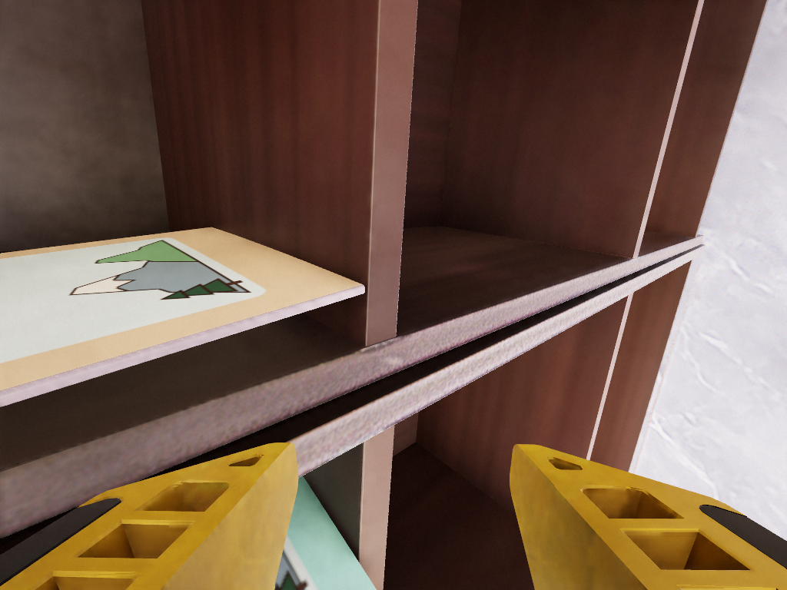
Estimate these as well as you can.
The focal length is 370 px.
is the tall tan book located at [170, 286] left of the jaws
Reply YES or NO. YES
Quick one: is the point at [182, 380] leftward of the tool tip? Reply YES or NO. YES
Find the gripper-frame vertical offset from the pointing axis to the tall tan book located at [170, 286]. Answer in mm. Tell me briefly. It's 21 mm up.
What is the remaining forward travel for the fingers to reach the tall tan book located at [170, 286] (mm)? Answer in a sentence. The forward offset of the tall tan book located at [170, 286] from the gripper's fingertips along the tool axis is 65 mm.
